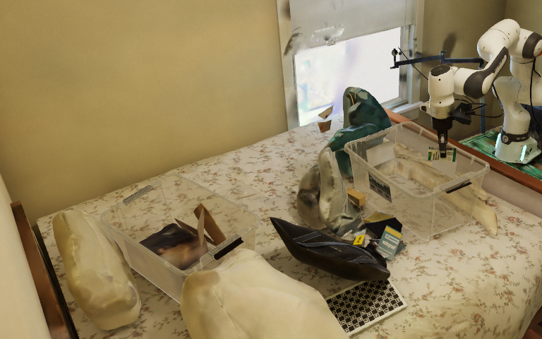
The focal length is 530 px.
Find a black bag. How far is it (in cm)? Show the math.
Position in the image: (353, 258)
Endpoints: (280, 237), (390, 275)
Size in pixels = √((390 - 280)² + (275 - 237)²) = 116 px
Physical size ≈ 42.3 cm
Distance = focal length · physical size / size in pixels = 530 · 42.3 / 116 = 193.3 cm
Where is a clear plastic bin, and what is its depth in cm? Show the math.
Position in the image: (387, 191)
Endpoints: (347, 142), (474, 211)
Size in pixels = √((474 - 347)² + (211 - 142)²) = 145 px
Physical size ≈ 62.7 cm
Distance = focal length · physical size / size in pixels = 530 · 62.7 / 145 = 229.2 cm
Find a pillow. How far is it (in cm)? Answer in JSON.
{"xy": [92, 274], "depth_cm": 181.5}
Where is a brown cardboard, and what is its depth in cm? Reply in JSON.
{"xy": [198, 212], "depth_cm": 212.5}
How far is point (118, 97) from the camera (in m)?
2.70
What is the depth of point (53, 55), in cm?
245.7
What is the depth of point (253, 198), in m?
2.56
